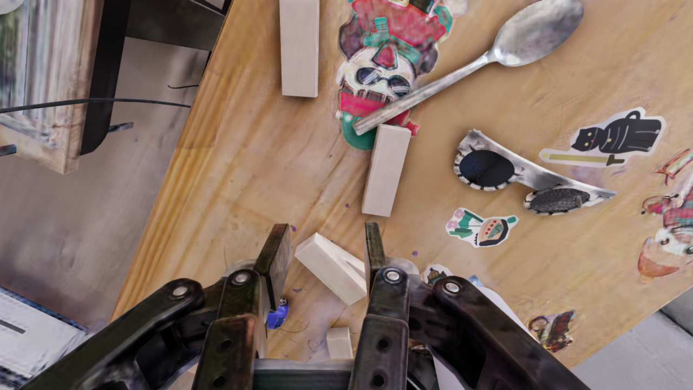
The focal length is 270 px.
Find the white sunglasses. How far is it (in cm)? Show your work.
Pixel: (477, 168)
Opposite edges: (461, 152), (582, 206)
Size in the image = √((582 - 461)² + (206 - 152)²) = 133 px
Physical size ≈ 10.7 cm
Distance = focal length × physical size / size in the image = 270 × 10.7 / 133 = 21.7 cm
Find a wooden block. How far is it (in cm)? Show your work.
Pixel: (293, 46)
Opposite edges: (281, 48), (318, 48)
Size in the image = 318 - 281 = 37 px
Physical size ≈ 2.5 cm
Distance = focal length × physical size / size in the image = 270 × 2.5 / 37 = 18.2 cm
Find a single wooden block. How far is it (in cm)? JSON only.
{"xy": [338, 349], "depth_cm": 30.7}
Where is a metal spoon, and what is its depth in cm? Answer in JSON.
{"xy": [545, 18], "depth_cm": 18.5}
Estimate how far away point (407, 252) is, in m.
0.27
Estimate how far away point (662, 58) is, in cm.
20.2
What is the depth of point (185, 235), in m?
0.27
